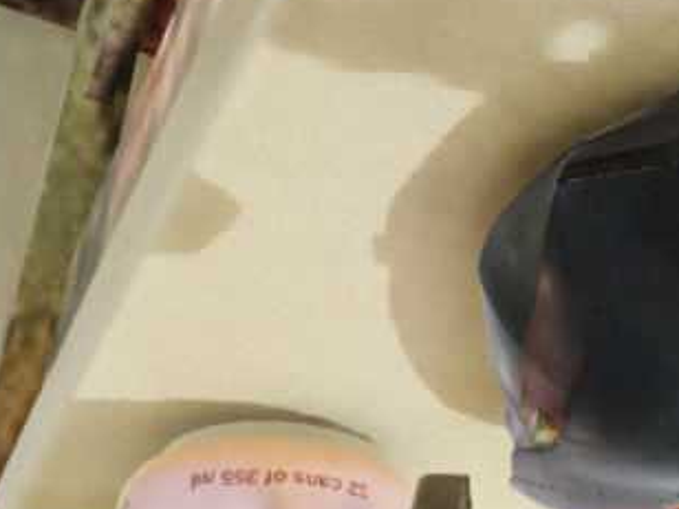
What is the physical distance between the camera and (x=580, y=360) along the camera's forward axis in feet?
0.495

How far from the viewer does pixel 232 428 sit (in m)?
0.239

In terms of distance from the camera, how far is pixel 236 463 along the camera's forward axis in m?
0.227

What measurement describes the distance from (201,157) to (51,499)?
0.478ft

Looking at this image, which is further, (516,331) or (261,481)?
(261,481)

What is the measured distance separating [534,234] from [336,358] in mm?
72

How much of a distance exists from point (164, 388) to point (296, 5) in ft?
0.361

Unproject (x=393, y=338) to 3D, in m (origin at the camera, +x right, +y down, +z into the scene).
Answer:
(0.010, 0.015, 0.208)

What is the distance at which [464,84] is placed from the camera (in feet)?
0.492

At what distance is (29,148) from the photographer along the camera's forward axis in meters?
1.028

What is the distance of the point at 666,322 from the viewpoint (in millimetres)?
143

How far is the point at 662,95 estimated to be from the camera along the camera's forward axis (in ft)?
0.485

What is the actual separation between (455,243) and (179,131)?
0.047 m

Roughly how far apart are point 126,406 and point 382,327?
2.48 inches

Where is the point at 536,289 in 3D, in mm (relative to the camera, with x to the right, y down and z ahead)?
(27, 5, 154)

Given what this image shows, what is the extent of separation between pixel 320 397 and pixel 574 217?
3.86 inches

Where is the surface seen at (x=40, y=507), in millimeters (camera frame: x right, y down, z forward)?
(-71, 62, 290)

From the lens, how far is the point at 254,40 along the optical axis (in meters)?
0.148

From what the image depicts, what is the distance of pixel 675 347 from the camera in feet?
0.469
